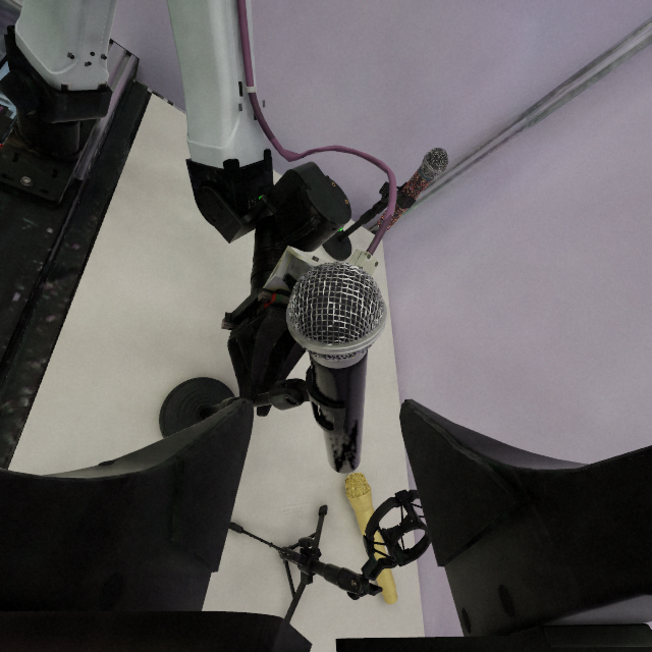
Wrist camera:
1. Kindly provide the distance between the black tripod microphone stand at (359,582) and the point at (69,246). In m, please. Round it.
~0.59 metres
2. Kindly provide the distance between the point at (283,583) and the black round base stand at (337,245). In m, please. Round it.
~0.71 metres
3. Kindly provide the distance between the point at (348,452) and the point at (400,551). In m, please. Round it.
~0.19 metres
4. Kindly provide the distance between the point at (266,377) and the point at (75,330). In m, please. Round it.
~0.29 metres
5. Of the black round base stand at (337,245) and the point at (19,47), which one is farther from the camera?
The black round base stand at (337,245) is farther.
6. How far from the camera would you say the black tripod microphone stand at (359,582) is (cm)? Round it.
34 centimetres.
